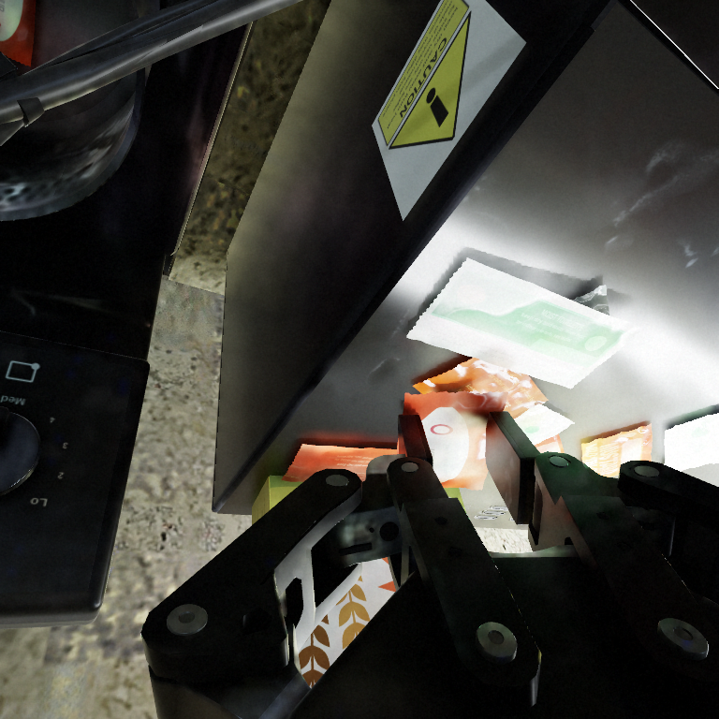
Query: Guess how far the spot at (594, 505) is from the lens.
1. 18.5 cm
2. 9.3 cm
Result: 2
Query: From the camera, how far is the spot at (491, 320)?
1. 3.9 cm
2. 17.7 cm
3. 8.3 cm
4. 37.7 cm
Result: 2
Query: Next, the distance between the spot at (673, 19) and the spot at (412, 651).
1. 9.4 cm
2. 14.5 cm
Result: 2
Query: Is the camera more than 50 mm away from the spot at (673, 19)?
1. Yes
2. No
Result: 1
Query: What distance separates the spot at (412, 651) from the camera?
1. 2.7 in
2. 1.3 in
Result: 1
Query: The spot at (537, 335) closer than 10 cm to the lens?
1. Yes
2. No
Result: 2
